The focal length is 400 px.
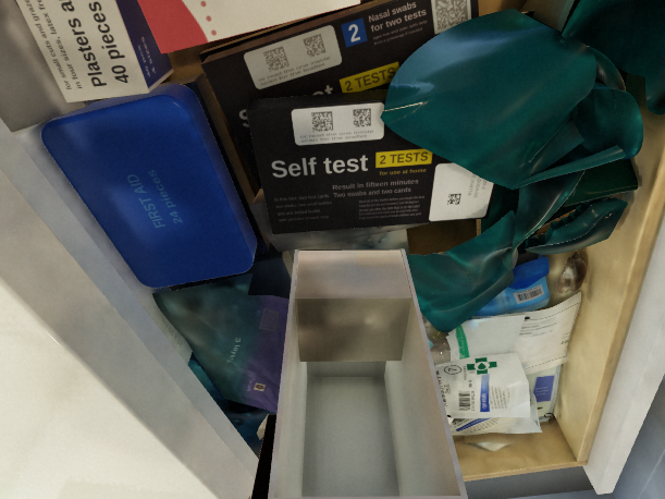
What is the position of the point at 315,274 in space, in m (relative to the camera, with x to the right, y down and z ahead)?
(-0.005, 0.008, 0.122)

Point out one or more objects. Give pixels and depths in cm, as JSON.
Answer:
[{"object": "dark green plastic packet", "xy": [576, 123], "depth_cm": 28.8}, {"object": "blue packet", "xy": [521, 280], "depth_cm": 39.1}, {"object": "white packet", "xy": [542, 340], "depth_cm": 43.6}, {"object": "blue case", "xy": [147, 216], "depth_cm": 30.7}, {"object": "white open box", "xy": [346, 411], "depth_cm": 16.2}]

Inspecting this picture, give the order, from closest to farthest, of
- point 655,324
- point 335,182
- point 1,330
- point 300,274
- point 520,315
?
point 300,274 → point 1,330 → point 335,182 → point 655,324 → point 520,315

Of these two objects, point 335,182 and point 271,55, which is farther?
point 335,182

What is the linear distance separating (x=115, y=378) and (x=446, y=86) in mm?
255

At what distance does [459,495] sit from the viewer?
73 mm

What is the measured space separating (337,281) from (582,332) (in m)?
0.42

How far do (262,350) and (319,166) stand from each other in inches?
7.72

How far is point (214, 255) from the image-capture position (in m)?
0.33

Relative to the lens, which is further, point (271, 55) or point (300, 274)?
point (271, 55)

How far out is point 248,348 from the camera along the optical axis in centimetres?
38.3

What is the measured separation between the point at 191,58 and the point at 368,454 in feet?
0.94

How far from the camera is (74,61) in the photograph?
24.0 centimetres

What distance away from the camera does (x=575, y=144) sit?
0.874 ft

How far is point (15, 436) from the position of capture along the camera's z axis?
236 mm

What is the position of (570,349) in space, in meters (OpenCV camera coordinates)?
(0.280, 0.117, 0.467)

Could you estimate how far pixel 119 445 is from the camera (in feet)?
0.80

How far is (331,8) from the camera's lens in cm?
21.7
